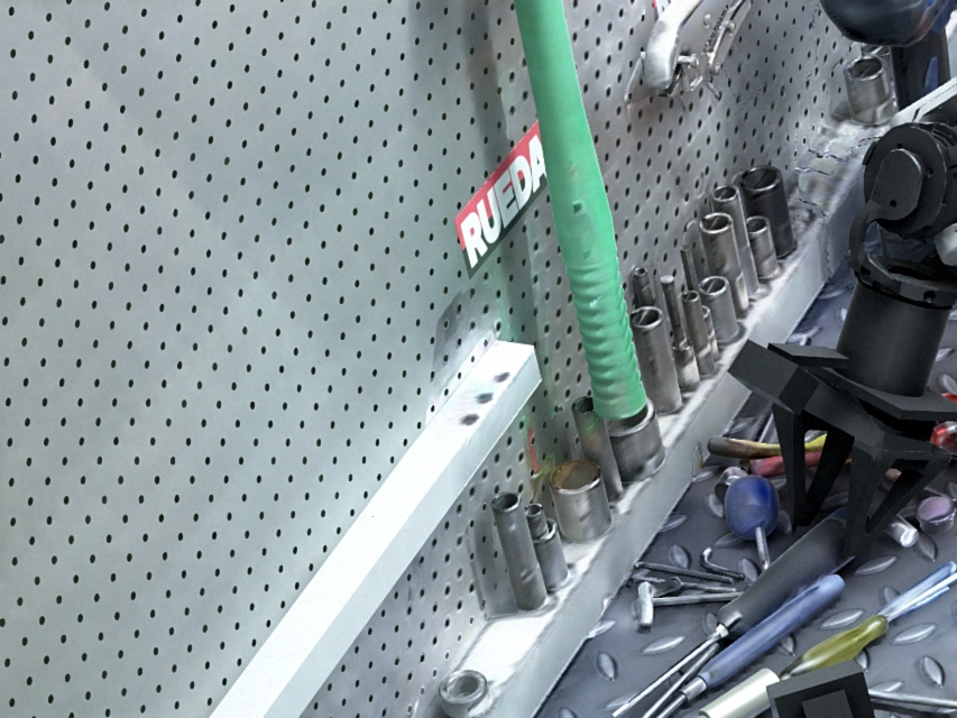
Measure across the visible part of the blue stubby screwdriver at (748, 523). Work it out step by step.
True size ~ 2.8 cm
Endpoints: (728, 523), (776, 523)
Size in pixels = 776 - 728 = 48 px
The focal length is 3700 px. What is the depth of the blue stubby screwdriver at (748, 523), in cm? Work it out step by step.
Depth = focal length * true size / size in pixels = 3700 * 2.8 / 48 = 215.8 cm
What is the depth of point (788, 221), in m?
2.359
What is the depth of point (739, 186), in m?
2.347
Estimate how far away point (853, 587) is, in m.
2.153
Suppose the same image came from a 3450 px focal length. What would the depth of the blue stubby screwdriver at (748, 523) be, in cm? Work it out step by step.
Depth = focal length * true size / size in pixels = 3450 * 2.8 / 48 = 201.2 cm
